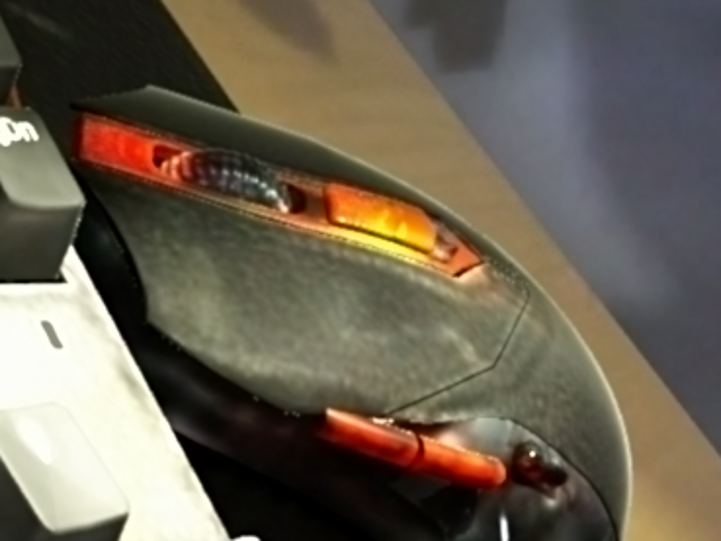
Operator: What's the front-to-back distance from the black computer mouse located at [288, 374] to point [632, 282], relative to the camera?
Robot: The depth gap between the black computer mouse located at [288, 374] and the farther point [632, 282] is 57.0 cm.
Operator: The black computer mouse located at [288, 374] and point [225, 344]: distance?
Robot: In the real scene, the black computer mouse located at [288, 374] and point [225, 344] are separated by 0.9 cm, point to point.
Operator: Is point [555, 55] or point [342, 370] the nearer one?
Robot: Looking at point [555, 55] and point [342, 370], the camera sits closer to point [342, 370].
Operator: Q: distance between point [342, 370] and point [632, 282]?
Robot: The distance from point [342, 370] to point [632, 282] is 58.3 cm.
